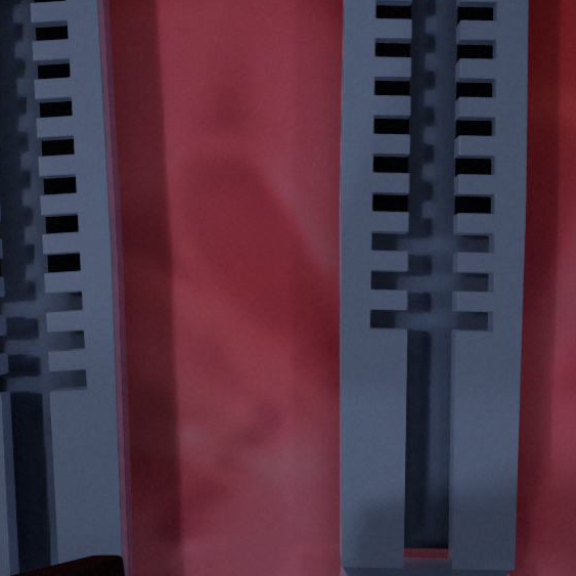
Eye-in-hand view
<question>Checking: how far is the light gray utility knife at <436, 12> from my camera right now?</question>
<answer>~138 millimetres.</answer>
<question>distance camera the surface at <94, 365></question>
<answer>~133 millimetres.</answer>
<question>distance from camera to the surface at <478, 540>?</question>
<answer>~131 millimetres.</answer>
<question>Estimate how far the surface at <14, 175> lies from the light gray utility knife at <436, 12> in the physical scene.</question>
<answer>~60 millimetres.</answer>
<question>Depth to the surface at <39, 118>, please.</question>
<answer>~133 millimetres.</answer>
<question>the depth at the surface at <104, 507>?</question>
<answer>~132 millimetres.</answer>
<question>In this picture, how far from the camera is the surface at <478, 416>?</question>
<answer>~131 millimetres.</answer>
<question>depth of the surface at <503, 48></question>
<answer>~132 millimetres.</answer>
